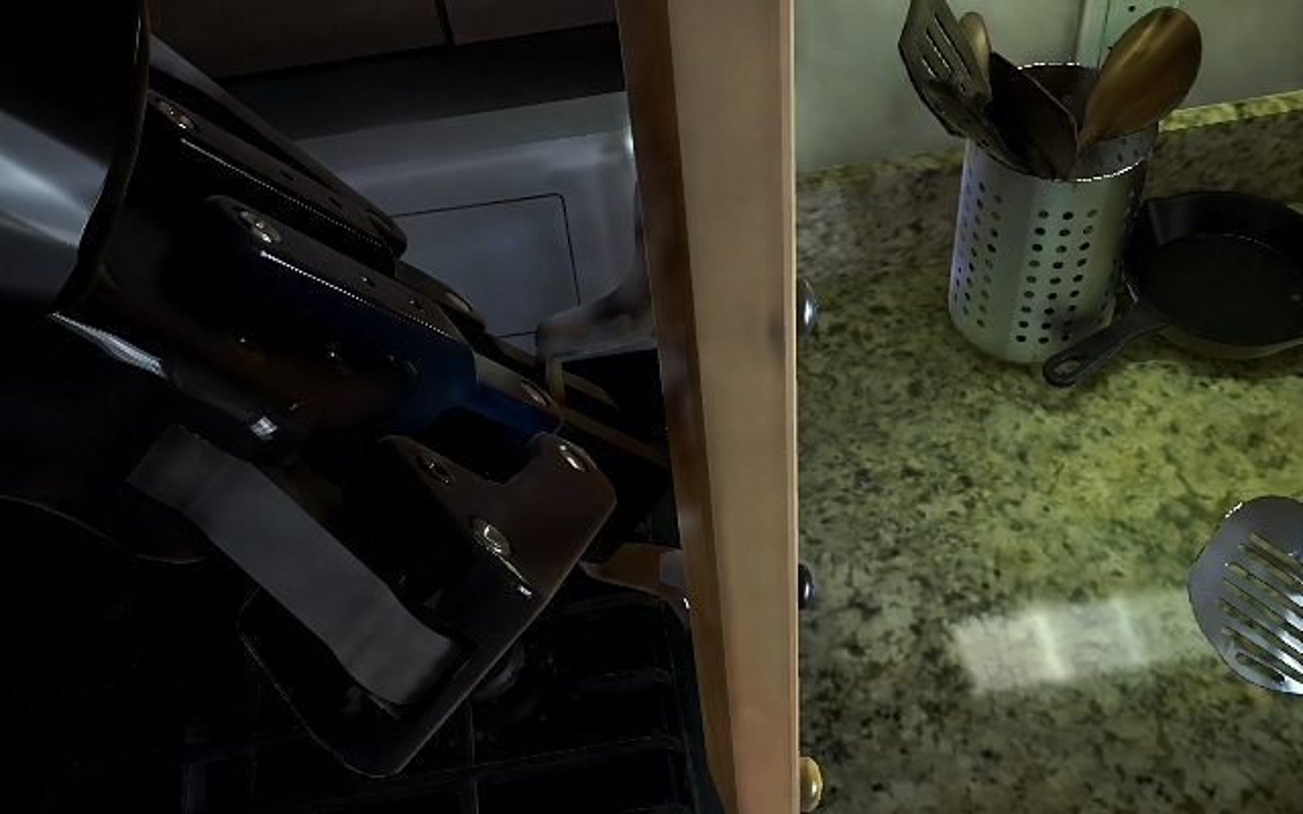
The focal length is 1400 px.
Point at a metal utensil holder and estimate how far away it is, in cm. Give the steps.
Position in the image: (1029, 336)
Edges: (957, 228), (1127, 248)
Size in the image = √((1127 − 957)² + (248 − 228)²) = 171 px
Real size ≈ 11.5 cm
Distance = focal length × real size ÷ size in the image = 1400 × 11.5 ÷ 171 = 94.2 cm
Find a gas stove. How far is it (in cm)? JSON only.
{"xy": [601, 607], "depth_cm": 89.7}
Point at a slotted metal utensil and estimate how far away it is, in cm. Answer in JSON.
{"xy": [1220, 548], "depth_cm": 62.8}
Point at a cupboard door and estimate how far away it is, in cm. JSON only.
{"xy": [693, 147], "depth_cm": 15.3}
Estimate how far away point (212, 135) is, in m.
0.175
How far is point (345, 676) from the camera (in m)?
0.140
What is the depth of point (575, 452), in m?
0.192
